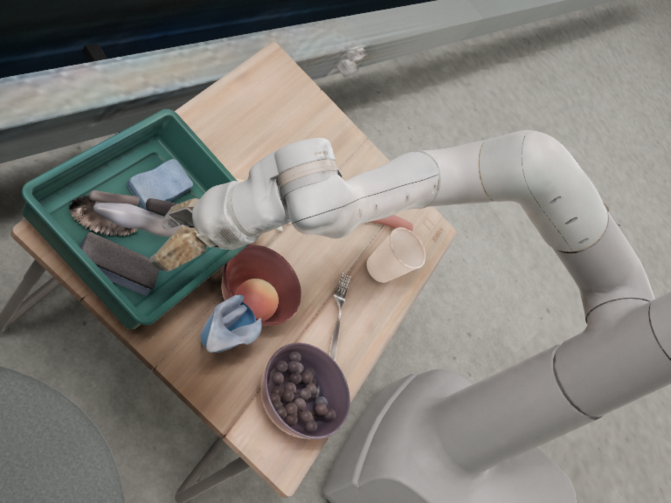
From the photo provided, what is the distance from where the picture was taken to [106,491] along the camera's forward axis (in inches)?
39.95

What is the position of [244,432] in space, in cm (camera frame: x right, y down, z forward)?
(-14.4, 28.6, 125.0)

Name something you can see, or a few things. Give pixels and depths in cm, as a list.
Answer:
- silver fork (341, 301): 149.3 cm
- scrubbing brush (102, 214): 124.0 cm
- white cup (399, 246): 158.8 cm

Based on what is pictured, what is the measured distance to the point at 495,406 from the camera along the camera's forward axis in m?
1.570

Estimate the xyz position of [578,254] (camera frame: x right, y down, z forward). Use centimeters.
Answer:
(41.6, 0.5, 135.7)

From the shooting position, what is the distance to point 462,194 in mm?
1285

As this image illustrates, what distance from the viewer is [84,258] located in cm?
115.1

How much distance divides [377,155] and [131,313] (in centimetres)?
79.2

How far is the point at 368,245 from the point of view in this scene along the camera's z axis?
5.300ft

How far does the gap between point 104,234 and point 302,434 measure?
44.4 cm

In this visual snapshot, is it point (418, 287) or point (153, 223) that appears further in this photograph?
point (418, 287)

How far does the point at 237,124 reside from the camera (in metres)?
1.561

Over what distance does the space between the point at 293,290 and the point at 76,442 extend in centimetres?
47.6

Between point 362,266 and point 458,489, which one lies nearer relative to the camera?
point 362,266

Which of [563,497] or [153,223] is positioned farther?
[563,497]

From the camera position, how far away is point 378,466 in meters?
1.705

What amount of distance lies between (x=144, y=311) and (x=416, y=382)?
0.857 m

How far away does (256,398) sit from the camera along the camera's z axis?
1292 millimetres
